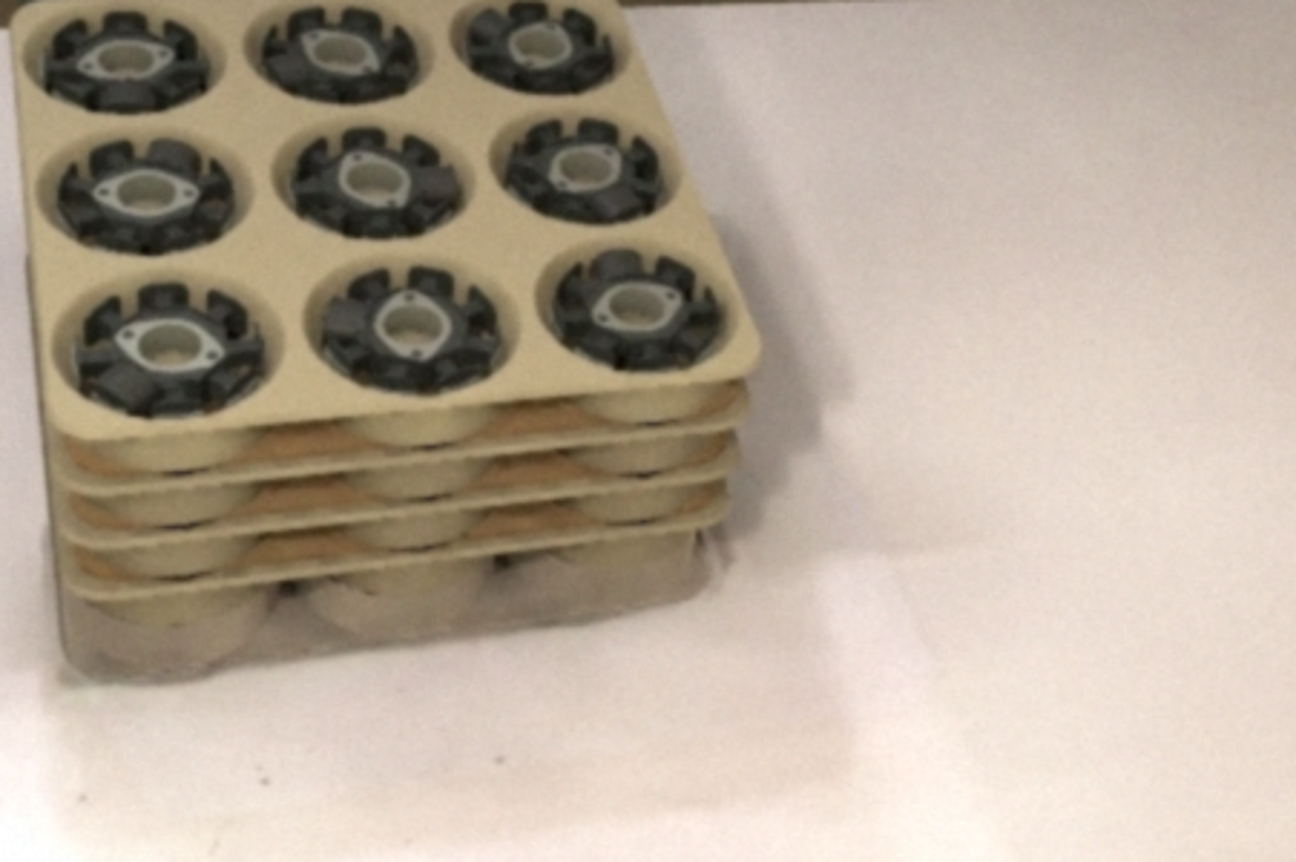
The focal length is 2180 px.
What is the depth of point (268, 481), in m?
1.06
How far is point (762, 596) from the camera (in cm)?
122.0
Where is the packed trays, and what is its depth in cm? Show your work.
Pixel: (375, 291)
Opposite edges: (35, 319), (723, 254)
Size in the image = sqrt((723 - 35)^2 + (319 - 254)^2) = 691 px
Real size ≈ 34.0 cm
Distance = focal length * real size / size in the image = 2180 * 34.0 / 691 = 107.3 cm
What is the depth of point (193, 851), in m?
1.03
